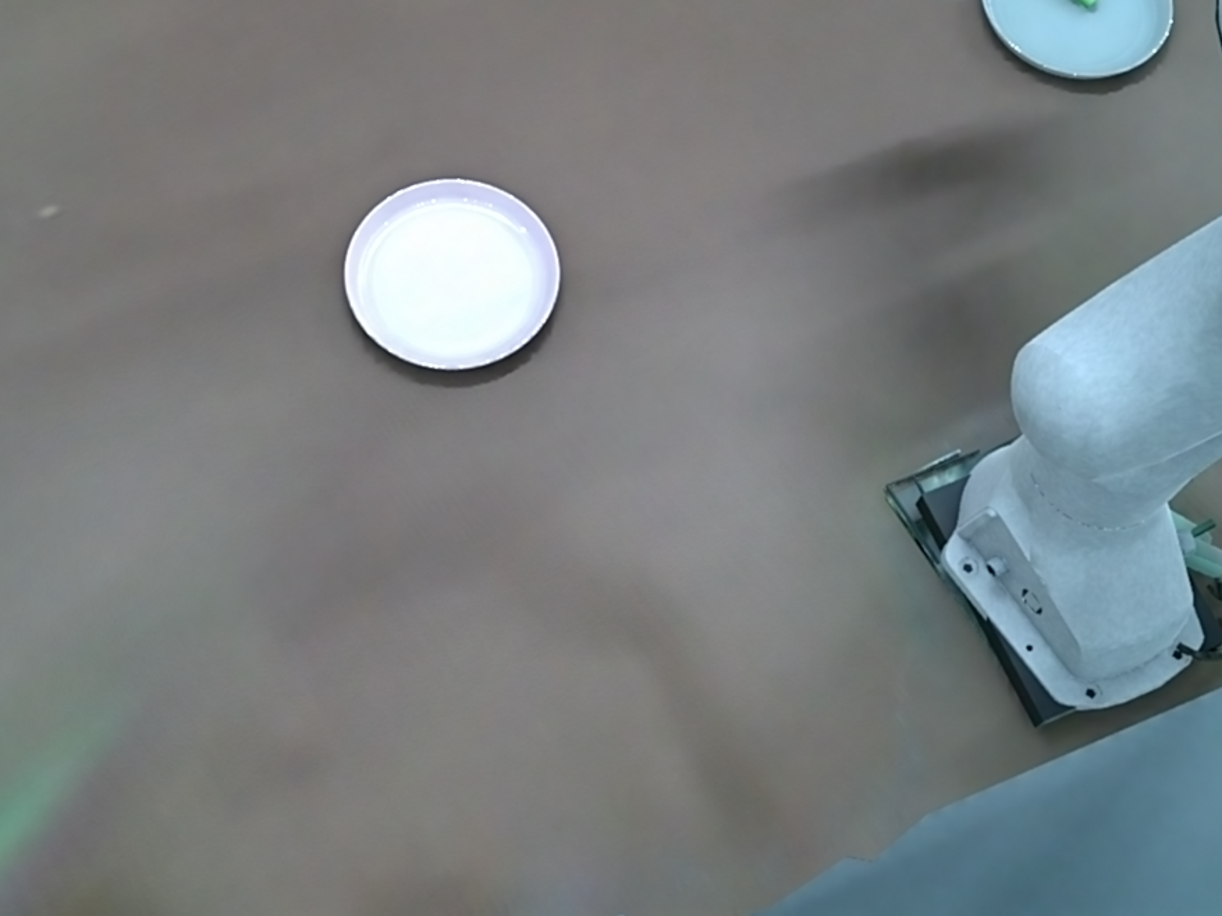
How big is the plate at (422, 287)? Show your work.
Actual size ≈ 18.5 cm
Opposite edges: (345, 274), (559, 274)
Apparent size = 559 - 345 = 214 px
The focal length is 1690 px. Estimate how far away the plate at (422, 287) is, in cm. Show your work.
Depth = focal length * actual size / apparent size = 1690 * 18.5 / 214 = 146.1 cm
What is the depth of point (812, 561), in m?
1.39
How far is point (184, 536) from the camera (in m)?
1.37
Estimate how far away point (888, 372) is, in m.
1.46
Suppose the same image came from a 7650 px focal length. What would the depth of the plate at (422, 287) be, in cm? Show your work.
Depth = focal length * actual size / apparent size = 7650 * 18.5 / 214 = 661.3 cm
